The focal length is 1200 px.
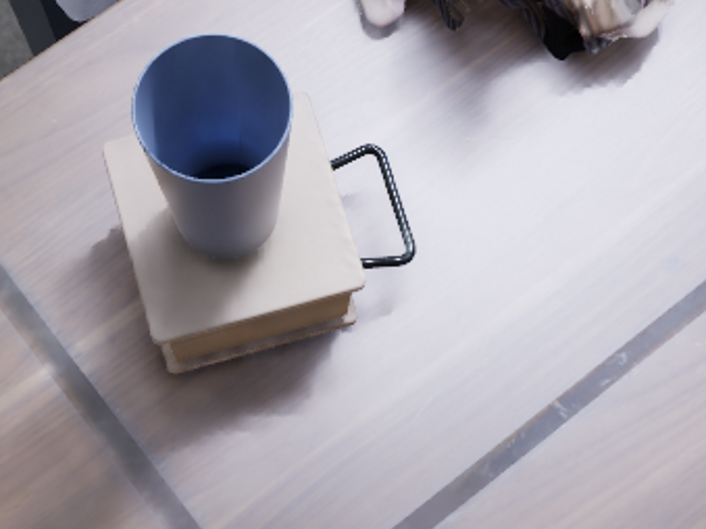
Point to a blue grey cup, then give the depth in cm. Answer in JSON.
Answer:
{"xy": [186, 98], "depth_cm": 72.6}

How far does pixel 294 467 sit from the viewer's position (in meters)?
0.884

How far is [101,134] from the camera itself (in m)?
0.951

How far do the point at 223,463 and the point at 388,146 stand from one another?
282 millimetres

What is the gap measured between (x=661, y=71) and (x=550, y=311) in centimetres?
22.3

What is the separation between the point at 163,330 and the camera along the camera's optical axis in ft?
2.606

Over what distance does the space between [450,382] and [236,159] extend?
0.787ft

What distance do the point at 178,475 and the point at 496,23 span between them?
446 millimetres

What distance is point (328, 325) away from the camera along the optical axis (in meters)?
0.906

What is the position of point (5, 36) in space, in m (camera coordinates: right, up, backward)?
(-0.557, 0.365, -1.918)

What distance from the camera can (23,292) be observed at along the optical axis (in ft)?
2.987

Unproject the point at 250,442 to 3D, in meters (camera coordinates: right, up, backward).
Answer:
(-0.076, -0.133, -0.887)

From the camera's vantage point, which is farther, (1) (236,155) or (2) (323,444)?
(2) (323,444)

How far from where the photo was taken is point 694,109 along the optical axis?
985mm

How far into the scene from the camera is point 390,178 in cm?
89.6

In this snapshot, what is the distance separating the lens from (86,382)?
89.3 centimetres
